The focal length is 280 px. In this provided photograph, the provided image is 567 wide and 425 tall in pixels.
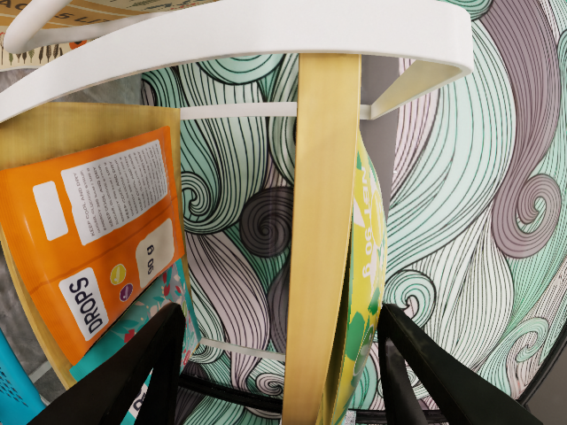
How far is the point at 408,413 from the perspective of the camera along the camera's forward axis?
2.98 inches

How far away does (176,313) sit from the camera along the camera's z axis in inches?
3.70

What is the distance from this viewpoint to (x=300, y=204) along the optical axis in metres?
0.055

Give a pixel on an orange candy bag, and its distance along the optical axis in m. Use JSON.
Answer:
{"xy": [123, 230], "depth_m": 0.164}

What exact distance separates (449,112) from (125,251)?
1.427 ft

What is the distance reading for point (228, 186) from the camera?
0.454 meters

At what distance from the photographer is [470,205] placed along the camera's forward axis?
370mm

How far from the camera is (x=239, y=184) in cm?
44.9

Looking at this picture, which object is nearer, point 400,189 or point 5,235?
point 5,235

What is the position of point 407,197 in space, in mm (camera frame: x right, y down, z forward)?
(190, -24, 392)

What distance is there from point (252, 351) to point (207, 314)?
0.252 m

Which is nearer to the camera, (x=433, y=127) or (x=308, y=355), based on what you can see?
(x=308, y=355)

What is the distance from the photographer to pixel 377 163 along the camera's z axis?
0.246 meters

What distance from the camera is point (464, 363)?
0.441 meters

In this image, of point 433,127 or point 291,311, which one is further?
point 433,127

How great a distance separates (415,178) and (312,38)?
39.1 centimetres

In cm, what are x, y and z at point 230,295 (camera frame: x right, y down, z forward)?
(-10.2, 16.0, 51.2)

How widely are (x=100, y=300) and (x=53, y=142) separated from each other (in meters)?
0.106
